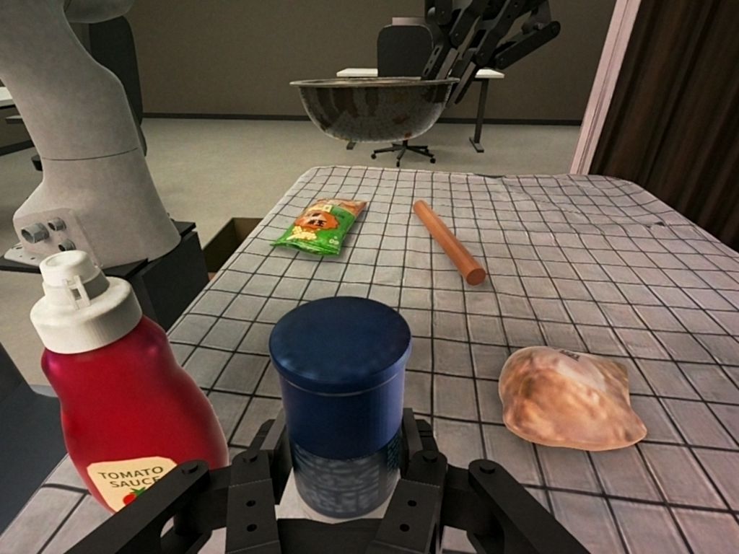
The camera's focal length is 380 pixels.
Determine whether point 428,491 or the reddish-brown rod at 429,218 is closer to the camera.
I'd say point 428,491.
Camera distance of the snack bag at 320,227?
About 551 millimetres from the camera.
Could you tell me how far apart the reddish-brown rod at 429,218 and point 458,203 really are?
Looks like 151 millimetres.
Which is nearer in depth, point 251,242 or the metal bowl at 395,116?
It looks like the metal bowl at 395,116 is nearer.
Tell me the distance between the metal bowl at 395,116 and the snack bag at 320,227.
They're about 300 millimetres apart.
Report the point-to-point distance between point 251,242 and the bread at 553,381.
Somewhere around 438 millimetres.
